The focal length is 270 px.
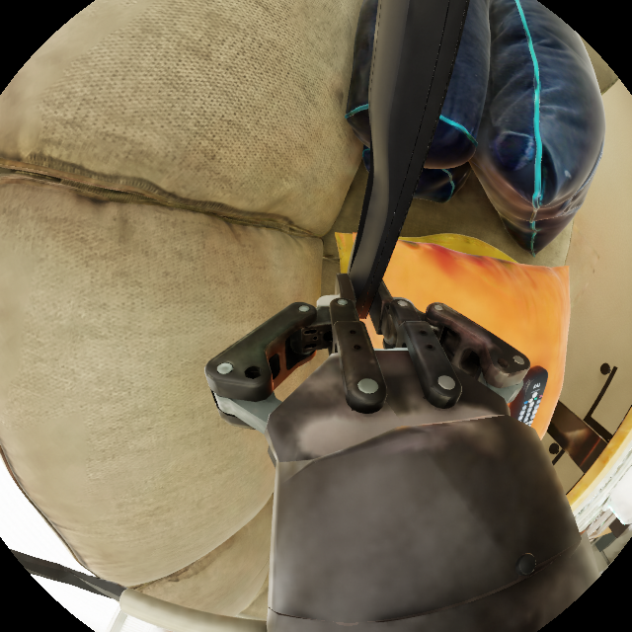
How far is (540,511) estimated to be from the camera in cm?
2.2

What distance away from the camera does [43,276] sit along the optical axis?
10.0cm

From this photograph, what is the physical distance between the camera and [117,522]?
0.496 feet

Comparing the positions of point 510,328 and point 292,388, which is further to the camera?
point 292,388

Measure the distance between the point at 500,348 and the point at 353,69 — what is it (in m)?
0.305

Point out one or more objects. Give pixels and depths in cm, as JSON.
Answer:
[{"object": "remote", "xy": [403, 135], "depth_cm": 6.1}, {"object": "dark blue cushion", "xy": [530, 190], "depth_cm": 12.3}]

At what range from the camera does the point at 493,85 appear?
0.141 m

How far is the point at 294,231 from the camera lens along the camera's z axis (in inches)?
14.48

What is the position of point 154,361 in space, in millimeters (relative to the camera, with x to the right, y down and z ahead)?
(-120, 34, 171)

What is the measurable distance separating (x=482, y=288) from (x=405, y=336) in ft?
0.692

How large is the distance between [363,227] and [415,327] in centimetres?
5.9

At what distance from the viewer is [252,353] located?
9.1 cm

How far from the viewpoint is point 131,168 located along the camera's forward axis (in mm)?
131

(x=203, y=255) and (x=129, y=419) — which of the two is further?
(x=203, y=255)

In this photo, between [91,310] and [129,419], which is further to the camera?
[129,419]

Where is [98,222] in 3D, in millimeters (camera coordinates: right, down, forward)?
(-147, -63, 129)

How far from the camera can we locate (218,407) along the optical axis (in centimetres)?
9.2

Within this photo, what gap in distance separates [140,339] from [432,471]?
0.628 ft
